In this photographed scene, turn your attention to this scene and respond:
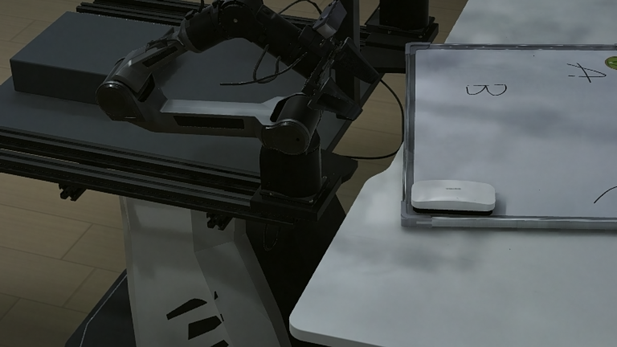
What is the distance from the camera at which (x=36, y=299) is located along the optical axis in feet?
10.438

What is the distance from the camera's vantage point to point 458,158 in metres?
2.190

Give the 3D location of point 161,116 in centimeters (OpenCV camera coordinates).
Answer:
(-23.4, -9.0, 209.8)

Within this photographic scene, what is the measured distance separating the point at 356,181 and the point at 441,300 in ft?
5.543

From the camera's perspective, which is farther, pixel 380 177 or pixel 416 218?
pixel 380 177

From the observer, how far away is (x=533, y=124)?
2.276m

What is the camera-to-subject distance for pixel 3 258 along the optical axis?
3.327 metres

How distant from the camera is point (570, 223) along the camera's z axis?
2.022 meters

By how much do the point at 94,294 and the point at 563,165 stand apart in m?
1.422

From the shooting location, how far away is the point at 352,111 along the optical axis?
195.9 centimetres

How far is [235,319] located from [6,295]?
93.3 cm

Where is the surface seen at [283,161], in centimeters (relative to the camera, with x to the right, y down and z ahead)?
(-4.0, -2.0, 207.7)

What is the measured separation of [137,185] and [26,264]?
117.9 centimetres

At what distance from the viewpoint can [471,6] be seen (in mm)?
2704

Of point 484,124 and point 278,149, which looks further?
point 484,124

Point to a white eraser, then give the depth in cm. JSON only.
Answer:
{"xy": [482, 195], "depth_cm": 204.6}

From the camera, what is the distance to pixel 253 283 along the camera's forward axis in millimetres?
2474

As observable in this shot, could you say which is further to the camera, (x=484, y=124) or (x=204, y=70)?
(x=204, y=70)
